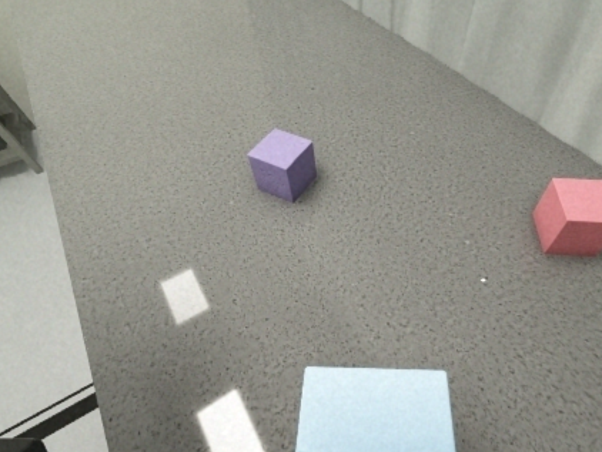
how far is the purple block at x=287, y=173 from the red block at x=562, y=227 in real life ~274 mm
Along the camera's optical axis, how much farther is the purple block at x=287, y=173 than the red block at x=562, y=227? ~87 mm
Let me know the depth of point x=270, y=301. ~350 mm
Point x=575, y=127 is how far from the camera? ~413 mm
Need to know if point x=522, y=428 is further from the camera than point x=233, y=121. Nope
Need depth of point x=46, y=74 from the camera. ~680 mm
